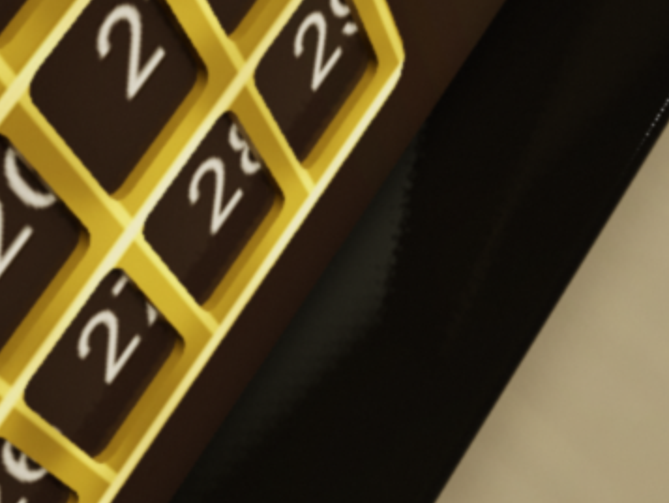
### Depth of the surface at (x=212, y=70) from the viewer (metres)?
0.081 m

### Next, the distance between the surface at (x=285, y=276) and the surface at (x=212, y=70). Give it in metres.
0.021 m

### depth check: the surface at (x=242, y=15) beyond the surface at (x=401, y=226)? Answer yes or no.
no

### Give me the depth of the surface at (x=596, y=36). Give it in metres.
0.109 m

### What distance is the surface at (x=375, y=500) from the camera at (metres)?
0.097 m

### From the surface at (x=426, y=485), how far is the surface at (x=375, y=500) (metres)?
0.004 m

